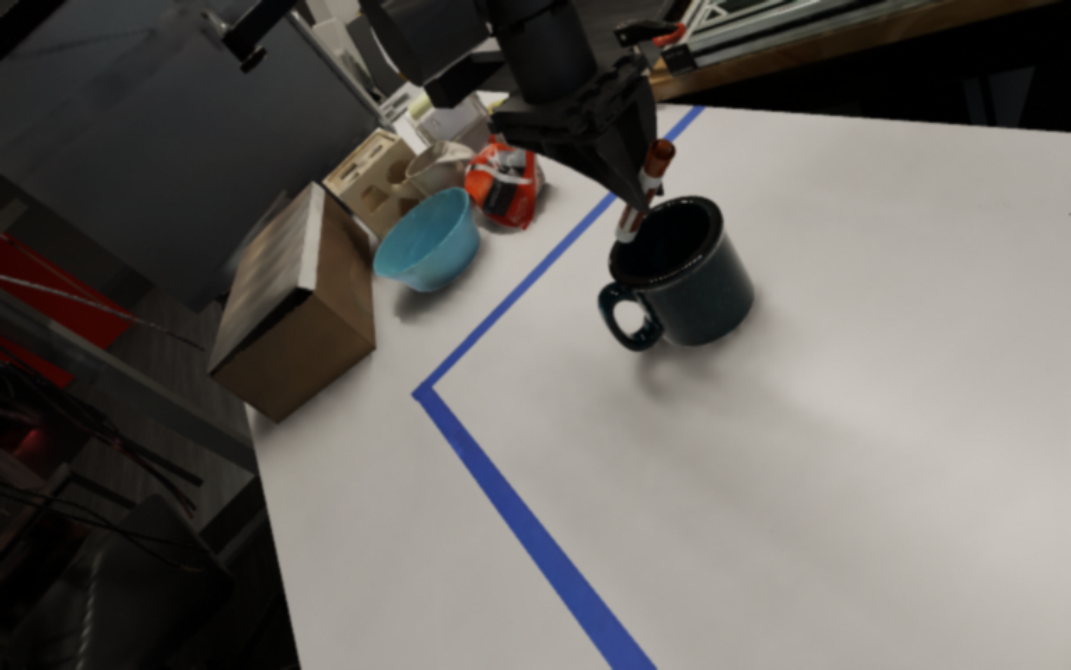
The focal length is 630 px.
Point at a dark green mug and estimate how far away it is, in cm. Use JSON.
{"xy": [703, 260], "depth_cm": 49.4}
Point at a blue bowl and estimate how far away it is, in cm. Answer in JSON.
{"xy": [435, 256], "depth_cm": 85.7}
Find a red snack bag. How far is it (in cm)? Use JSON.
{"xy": [508, 186], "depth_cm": 89.0}
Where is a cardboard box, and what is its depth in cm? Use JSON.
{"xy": [321, 334], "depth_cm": 88.1}
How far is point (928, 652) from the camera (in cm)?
33.4
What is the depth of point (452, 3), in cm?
36.2
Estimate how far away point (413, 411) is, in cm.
75.9
